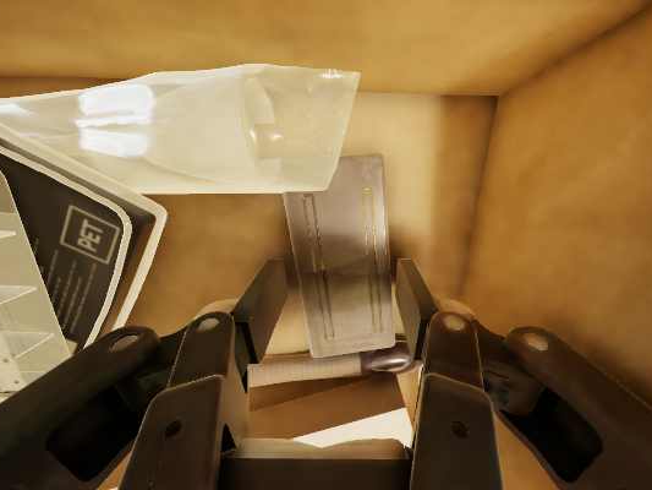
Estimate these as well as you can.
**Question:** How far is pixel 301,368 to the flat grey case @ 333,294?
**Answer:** 0.047 m.

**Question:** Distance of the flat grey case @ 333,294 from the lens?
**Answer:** 0.107 m.

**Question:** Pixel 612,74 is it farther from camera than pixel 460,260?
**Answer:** No.

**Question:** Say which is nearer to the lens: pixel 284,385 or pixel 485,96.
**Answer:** Pixel 485,96.

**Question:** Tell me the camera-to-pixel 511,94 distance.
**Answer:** 0.086 m.

